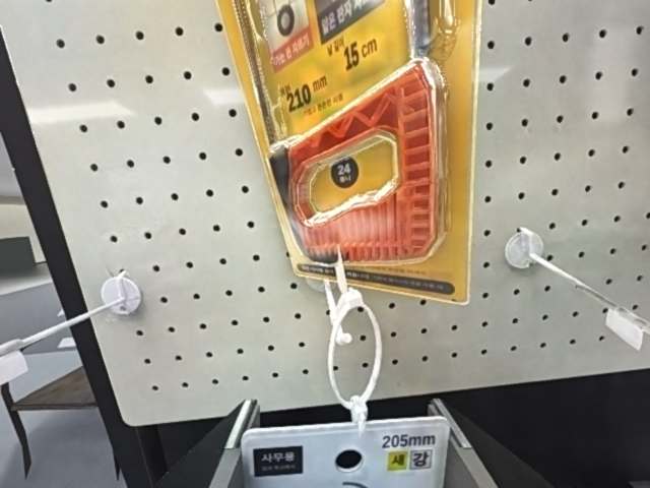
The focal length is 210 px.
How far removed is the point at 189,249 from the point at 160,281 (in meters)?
0.039

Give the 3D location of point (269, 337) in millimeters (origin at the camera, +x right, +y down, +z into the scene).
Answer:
(-51, 86, 190)

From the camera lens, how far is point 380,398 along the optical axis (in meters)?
0.204

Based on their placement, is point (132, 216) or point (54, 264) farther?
point (54, 264)

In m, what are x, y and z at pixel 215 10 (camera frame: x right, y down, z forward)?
(-0.079, -0.169, 0.149)

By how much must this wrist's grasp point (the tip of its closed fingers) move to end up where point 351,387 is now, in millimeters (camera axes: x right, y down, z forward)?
(18, 58, 103)

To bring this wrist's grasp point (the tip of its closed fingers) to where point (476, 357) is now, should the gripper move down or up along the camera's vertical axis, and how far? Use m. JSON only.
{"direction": "down", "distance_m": 0.027}

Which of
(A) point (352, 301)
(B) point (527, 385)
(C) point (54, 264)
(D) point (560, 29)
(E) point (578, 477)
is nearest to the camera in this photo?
(A) point (352, 301)

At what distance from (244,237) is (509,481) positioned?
0.605 feet

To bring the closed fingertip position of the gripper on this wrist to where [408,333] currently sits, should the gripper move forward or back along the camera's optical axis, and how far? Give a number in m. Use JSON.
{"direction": "forward", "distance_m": 0.095}

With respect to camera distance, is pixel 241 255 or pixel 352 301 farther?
pixel 241 255

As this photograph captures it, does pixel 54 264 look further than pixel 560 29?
Yes

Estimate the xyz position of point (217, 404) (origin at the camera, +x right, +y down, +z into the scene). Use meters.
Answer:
(-0.105, 0.157, 0.201)

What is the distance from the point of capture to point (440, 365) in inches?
7.86

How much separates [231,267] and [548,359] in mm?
317

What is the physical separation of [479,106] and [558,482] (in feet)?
1.789

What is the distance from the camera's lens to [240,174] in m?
0.167

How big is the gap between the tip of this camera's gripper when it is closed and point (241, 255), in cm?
13.4

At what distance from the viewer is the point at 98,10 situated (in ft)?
0.484

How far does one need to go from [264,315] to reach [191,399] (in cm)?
11.4

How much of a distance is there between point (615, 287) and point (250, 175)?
13.63 inches

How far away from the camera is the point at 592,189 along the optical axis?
0.577ft

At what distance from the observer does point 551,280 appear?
18.8 centimetres

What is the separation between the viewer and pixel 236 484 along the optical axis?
6.5 centimetres

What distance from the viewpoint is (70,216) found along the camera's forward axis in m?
0.169

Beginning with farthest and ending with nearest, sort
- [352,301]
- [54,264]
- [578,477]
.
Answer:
[578,477] > [54,264] > [352,301]

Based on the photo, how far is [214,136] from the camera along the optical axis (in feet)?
0.532
